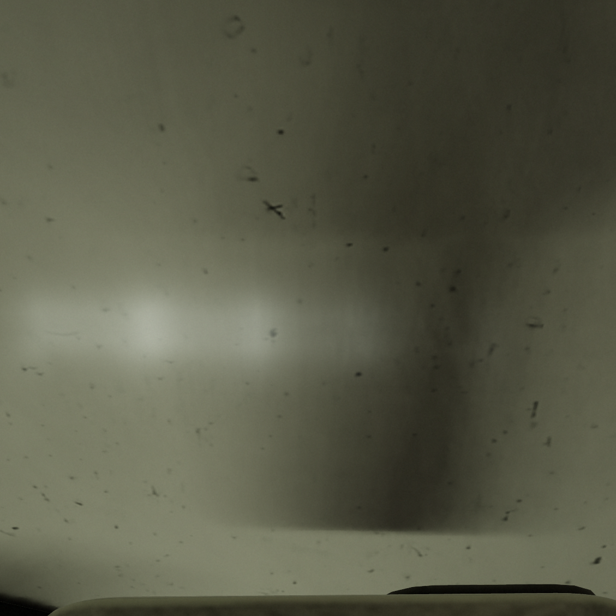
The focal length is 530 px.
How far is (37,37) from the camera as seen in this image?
0.399ft

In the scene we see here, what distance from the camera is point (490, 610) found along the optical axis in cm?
5.2

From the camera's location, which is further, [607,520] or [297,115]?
[607,520]

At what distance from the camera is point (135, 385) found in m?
0.17

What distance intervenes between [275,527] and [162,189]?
0.13 meters

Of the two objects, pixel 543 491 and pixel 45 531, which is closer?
pixel 543 491

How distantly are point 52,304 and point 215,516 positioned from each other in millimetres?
96

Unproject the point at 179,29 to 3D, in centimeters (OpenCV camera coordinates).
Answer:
(-2.8, -6.1, 11.9)

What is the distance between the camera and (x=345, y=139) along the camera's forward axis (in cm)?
12.8

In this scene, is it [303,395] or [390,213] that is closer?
[390,213]

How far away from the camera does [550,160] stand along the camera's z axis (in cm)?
12.7

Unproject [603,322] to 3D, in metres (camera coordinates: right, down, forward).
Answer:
(0.083, 0.004, 0.147)

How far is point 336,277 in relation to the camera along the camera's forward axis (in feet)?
0.48

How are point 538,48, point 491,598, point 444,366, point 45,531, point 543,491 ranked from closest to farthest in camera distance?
1. point 491,598
2. point 538,48
3. point 444,366
4. point 543,491
5. point 45,531

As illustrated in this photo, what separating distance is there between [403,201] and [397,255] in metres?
0.01

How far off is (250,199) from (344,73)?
37 millimetres

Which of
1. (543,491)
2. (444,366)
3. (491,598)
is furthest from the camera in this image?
(543,491)

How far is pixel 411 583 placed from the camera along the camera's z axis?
0.21 m

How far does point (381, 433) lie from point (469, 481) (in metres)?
0.04

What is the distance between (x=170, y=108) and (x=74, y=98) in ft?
0.07

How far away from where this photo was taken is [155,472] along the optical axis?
18.4 centimetres

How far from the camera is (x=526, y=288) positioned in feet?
0.47

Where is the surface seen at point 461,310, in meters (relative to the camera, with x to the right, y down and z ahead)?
(0.043, 0.001, 0.147)
